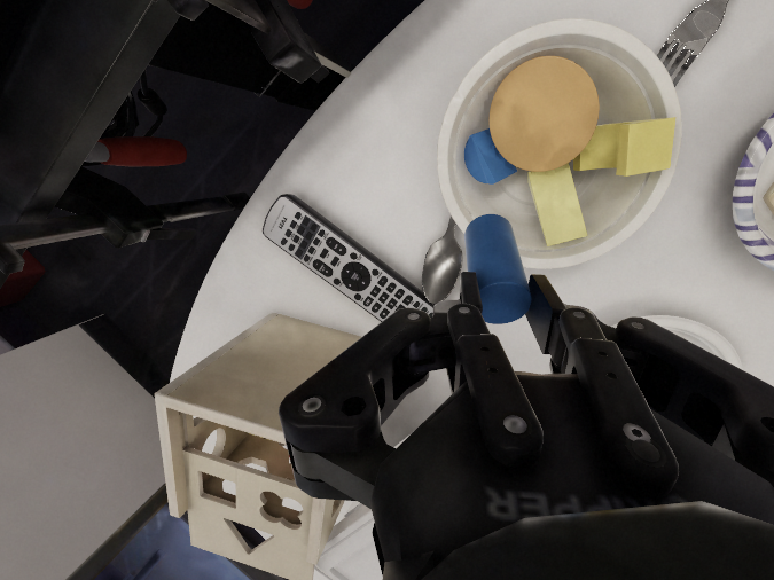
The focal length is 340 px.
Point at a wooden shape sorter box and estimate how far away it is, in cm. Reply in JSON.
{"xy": [225, 383], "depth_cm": 27.2}
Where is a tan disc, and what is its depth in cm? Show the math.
Position in the image: (556, 93)
Opposite edges: (506, 76), (581, 151)
Apparent span = sqrt((581 - 506)**2 + (151 - 76)**2) = 106 px
True span ~ 7.1 cm
Depth = focal length * true span / apparent span = 340 * 7.1 / 106 = 22.8 cm
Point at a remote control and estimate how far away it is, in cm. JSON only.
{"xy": [299, 227], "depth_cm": 31.4}
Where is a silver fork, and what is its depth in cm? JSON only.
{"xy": [711, 15], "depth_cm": 22.7}
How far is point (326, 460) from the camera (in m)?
0.077
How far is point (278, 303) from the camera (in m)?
0.375
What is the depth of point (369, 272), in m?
0.319
